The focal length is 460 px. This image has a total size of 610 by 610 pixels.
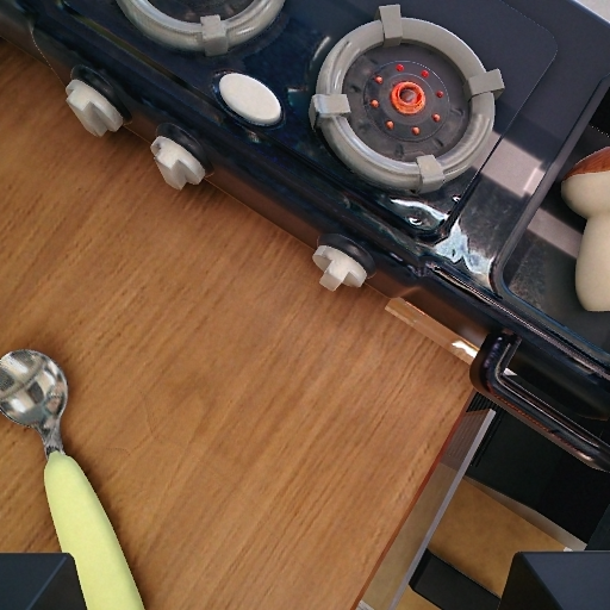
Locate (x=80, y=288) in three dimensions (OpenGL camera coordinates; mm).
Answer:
(-112, 8, -228)

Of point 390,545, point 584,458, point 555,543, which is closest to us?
point 584,458

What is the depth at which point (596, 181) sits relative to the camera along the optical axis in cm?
21.1

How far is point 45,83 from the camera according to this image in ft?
0.795

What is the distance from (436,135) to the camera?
0.664 ft

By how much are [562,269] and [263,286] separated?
6.09 inches

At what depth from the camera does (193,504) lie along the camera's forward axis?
21.7cm

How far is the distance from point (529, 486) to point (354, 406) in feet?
1.156

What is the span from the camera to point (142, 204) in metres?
0.237

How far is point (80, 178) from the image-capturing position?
0.236m

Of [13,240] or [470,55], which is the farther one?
[13,240]

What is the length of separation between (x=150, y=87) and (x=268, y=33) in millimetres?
58

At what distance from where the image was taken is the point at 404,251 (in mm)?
198

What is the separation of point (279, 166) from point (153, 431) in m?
0.139

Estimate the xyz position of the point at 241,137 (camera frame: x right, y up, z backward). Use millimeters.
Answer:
(-28, 73, -200)

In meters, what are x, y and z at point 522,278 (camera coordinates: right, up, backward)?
(0.111, 0.014, -0.232)

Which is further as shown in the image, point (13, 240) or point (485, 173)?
point (13, 240)

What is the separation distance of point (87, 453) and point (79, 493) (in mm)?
20

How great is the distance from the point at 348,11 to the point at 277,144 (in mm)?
74

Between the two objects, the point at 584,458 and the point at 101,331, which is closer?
the point at 584,458

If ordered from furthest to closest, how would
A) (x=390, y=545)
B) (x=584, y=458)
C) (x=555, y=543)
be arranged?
(x=555, y=543) > (x=390, y=545) > (x=584, y=458)

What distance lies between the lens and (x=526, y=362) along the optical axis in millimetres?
215

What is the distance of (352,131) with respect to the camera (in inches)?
7.67
